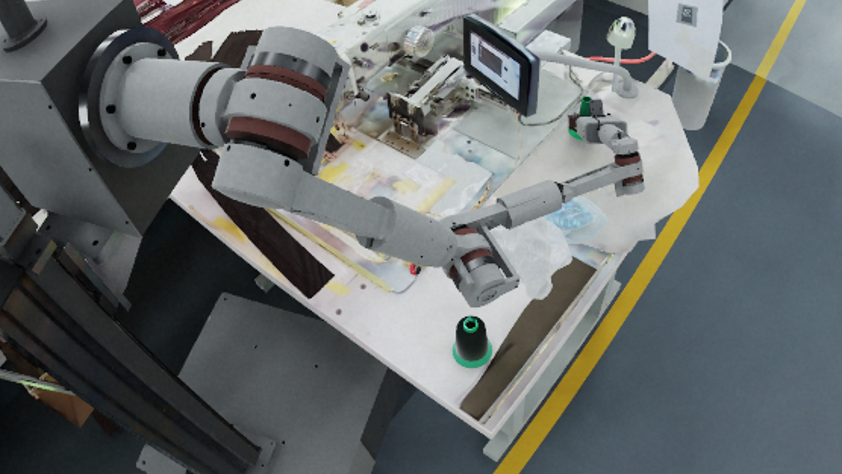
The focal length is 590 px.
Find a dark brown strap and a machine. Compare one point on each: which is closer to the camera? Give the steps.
Dark brown strap: at (323, 279), depth ~ 111.3 cm
Machine: at (449, 91), depth ~ 133.5 cm
Depths: 111.3 < 133.5
Closer to the camera: dark brown strap
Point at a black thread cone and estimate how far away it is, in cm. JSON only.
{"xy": [477, 346], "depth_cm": 96.3}
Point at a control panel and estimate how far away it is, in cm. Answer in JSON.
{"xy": [480, 58], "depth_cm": 113.6}
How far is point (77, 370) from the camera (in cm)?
71.7
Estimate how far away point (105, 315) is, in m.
0.729
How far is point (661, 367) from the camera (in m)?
1.847
